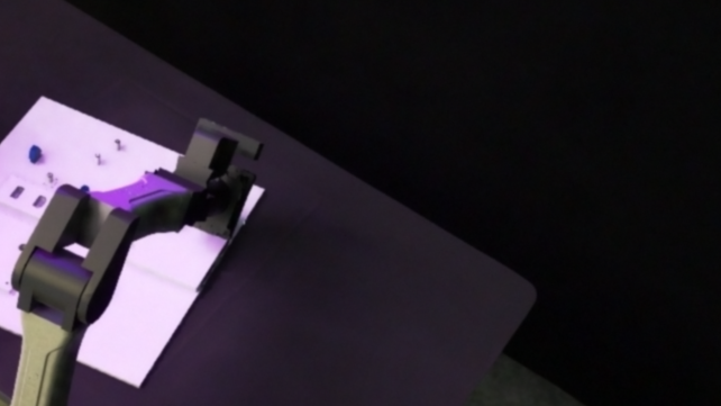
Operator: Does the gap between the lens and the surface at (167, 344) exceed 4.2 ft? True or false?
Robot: true
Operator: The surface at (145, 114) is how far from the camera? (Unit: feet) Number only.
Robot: 6.2
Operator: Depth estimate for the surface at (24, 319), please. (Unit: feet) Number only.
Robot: 4.2
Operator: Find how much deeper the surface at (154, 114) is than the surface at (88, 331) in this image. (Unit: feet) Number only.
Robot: 0.9
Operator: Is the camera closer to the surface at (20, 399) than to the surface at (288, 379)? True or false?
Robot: true
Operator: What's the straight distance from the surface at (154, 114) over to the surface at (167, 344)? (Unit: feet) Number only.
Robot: 1.4
